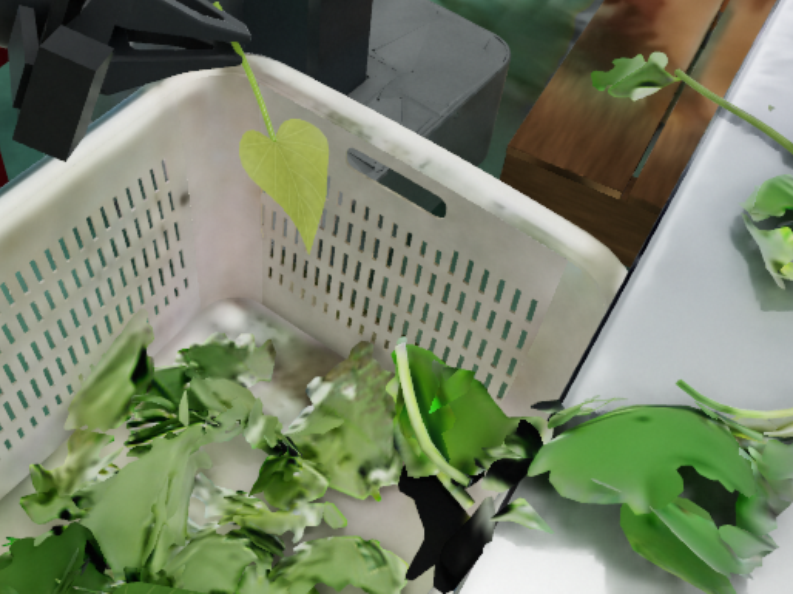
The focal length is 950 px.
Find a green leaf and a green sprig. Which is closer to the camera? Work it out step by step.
Green leaf: at (281, 159), depth ≈ 47.1 cm
Green sprig: at (628, 438), depth ≈ 32.1 cm
Comparison: 32.1 < 47.1
Closer: green sprig
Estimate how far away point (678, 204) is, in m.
0.422
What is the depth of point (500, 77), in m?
1.297
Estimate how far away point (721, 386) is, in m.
0.363
